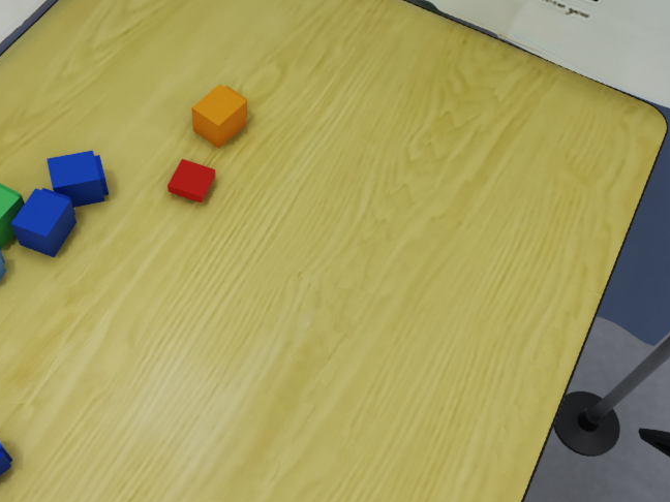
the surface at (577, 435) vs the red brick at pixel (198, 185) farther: the surface at (577, 435)
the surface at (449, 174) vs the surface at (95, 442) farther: the surface at (449, 174)
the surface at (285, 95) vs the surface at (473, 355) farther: the surface at (285, 95)
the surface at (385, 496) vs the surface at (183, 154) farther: the surface at (183, 154)
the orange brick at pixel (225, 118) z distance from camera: 72.3 cm
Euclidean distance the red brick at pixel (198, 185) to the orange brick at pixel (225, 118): 6.8 cm
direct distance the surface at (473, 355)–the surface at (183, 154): 31.4 cm
